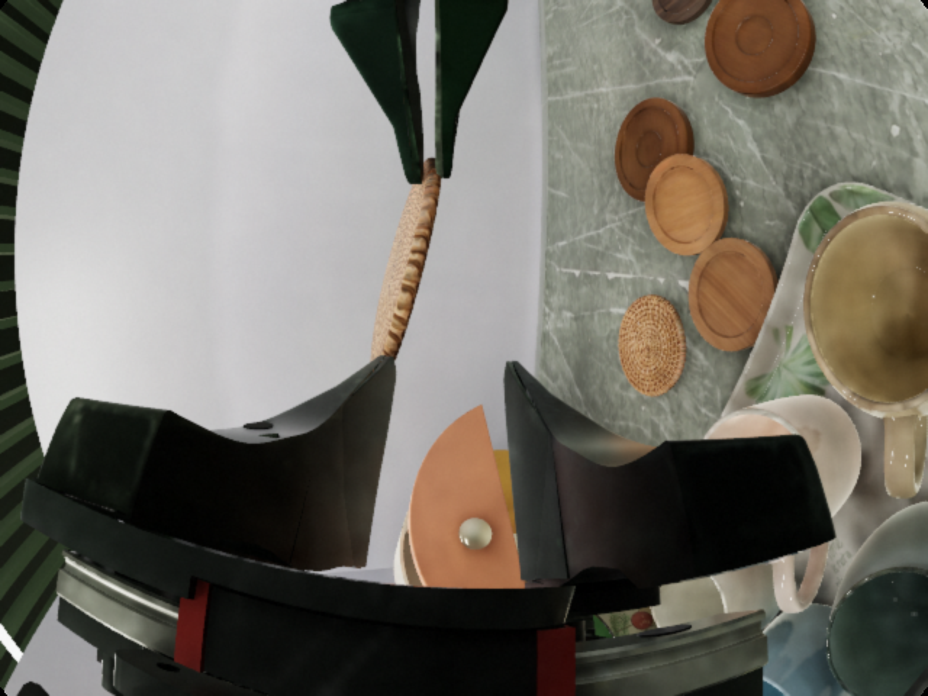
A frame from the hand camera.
Question: In which lateral direction, left or right, does the reddish brown coaster seen at <769, 31> sit relative to the gripper? Answer in a sentence.
Answer: From the hand's current position, the reddish brown coaster seen at <769, 31> is to the right.

Question: Checking: how far is the reddish brown coaster seen at <769, 31> from my camera right now? Answer in a sentence.
Answer: Along the camera's viewing axis, the reddish brown coaster seen at <769, 31> is 17 cm out.

Question: How far does the TCP still need to travel forward to reach the level of the spot at pixel <746, 102>? Answer in a sentence.
Answer: Moving straight along its axis, the tool tip reaches the level of the spot at pixel <746, 102> after 21 cm.

Question: To center the gripper on the light brown coaster seen at <703, 208>, go left or right? Answer in a sentence.
Answer: The light brown coaster seen at <703, 208> is positioned to the gripper's right.

Question: I need the approach-axis distance from the fingertips to the light brown coaster seen at <703, 208>. Answer in a sentence.
Answer: Depth-wise, along the approach, the light brown coaster seen at <703, 208> lies in front of the fingers by 18 cm.

